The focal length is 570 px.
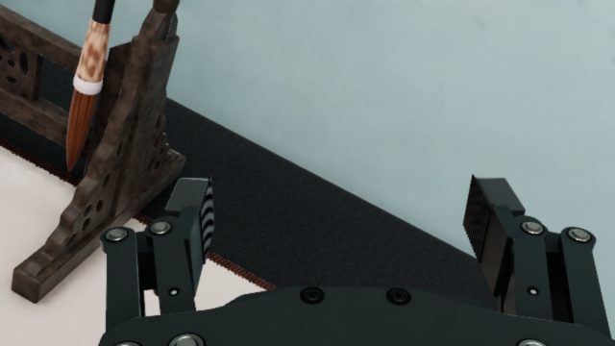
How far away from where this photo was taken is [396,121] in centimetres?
46.7

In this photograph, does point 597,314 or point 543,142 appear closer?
point 597,314

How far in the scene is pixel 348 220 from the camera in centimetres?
44.7

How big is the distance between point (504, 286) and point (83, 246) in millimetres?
234

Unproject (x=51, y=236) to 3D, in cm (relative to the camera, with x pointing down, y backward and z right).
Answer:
(3.2, -28.6, -12.8)

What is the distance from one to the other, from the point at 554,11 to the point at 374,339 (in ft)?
1.197

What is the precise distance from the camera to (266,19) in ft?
1.513

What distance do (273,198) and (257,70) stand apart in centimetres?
11.8

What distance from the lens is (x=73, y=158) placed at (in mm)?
308

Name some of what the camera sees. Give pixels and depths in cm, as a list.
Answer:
- dark brown wooden brush rack (134, 121): 29.0 cm
- hanging brush (102, 12): 26.2 cm

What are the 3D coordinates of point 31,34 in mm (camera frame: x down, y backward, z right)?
(-71, -294, -142)

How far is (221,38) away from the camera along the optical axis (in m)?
0.480

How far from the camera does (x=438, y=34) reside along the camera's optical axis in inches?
16.79

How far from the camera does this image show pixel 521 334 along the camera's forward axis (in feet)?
0.334

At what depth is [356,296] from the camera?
0.109 metres

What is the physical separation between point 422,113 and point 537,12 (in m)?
0.111

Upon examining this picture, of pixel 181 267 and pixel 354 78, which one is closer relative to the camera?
pixel 181 267

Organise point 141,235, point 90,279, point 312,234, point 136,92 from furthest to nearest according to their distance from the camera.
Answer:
1. point 312,234
2. point 90,279
3. point 136,92
4. point 141,235
